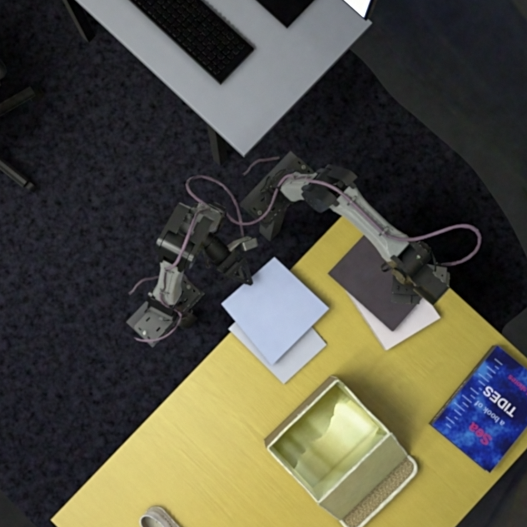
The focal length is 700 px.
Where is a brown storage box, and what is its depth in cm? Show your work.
Location: (328, 440)
Edge pixels: (296, 408), (387, 502)
Size in pixels = sqrt((387 - 296)^2 + (502 - 408)^2) = 131 px
True size ≈ 36.0 cm
Depth = focal length * true size / size in pixels = 700 * 36.0 / 131 = 192.4 cm
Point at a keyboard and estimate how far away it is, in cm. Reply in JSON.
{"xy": [177, 15], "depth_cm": 201.2}
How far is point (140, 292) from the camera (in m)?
2.730
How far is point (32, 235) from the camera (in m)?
2.764
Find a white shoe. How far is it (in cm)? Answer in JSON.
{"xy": [160, 525], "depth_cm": 192.4}
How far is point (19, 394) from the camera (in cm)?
272.1
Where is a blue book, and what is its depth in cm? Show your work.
Location: (494, 380)
Edge pixels: (458, 449), (524, 367)
Size in pixels = sqrt((524 - 458)^2 + (449 - 367)^2) = 105 px
True size ≈ 28.1 cm
Depth = focal length * true size / size in pixels = 700 * 28.1 / 105 = 187.3 cm
